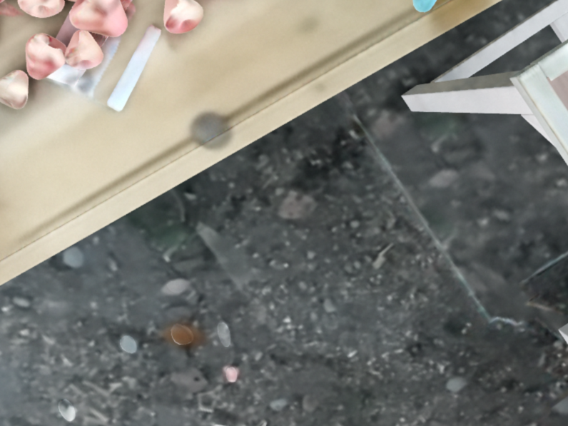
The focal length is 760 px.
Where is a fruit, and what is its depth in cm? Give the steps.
Location: (3, 92)
Edge pixels: (8, 106), (10, 72)
Span in pixels = √((10 - 8)² + (106 - 72)²) = 34 px
Real span ≈ 2.9 cm
Depth = focal length · real span / span in pixels = 760 · 2.9 / 34 = 64.8 cm
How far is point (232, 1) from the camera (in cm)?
63.3
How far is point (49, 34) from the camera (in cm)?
64.4
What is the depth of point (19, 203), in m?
0.651
